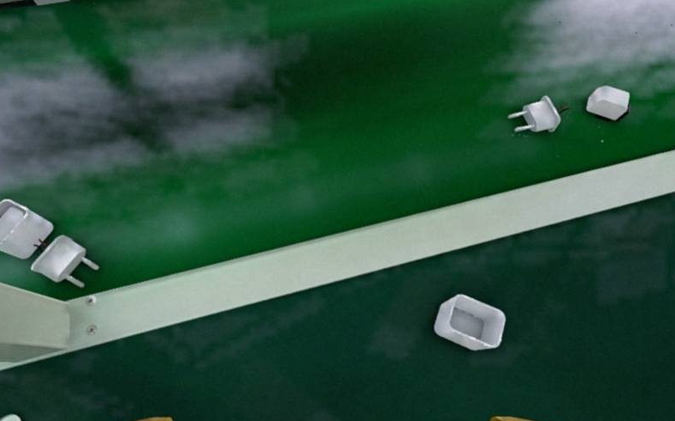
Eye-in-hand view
- What's the z-distance of the white adapter shell seen at column 476, row 316 from the camera?
- 28.4 cm.
- Can you tell how far point column 495, row 356 is from the camera?
- 27.4 cm.
- What's the distance from my viewpoint to point column 643, row 387?
- 27.4 cm.
